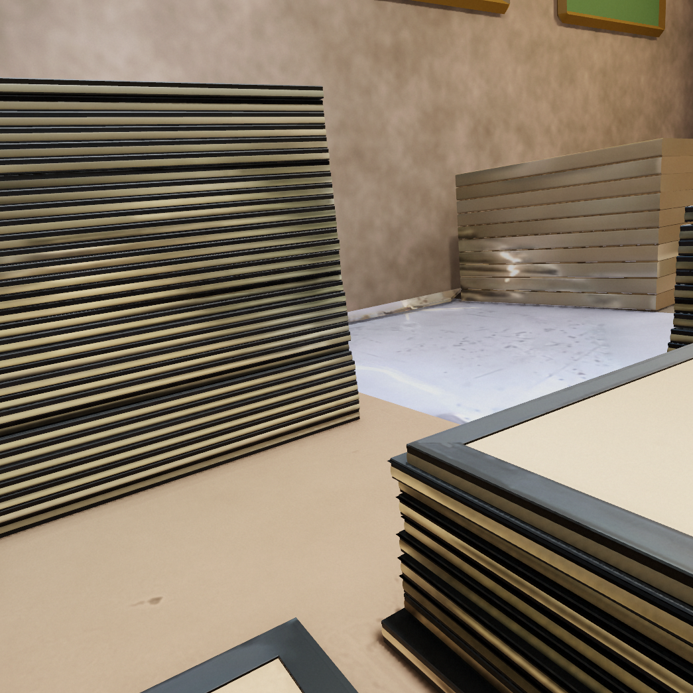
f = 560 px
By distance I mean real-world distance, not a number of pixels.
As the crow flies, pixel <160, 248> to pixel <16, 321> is 5.2 inches.
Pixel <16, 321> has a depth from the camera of 18.1 inches.
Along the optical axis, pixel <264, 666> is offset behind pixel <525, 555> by 1.4 inches.
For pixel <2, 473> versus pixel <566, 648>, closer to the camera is pixel <566, 648>.
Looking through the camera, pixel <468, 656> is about 10.1 inches away.
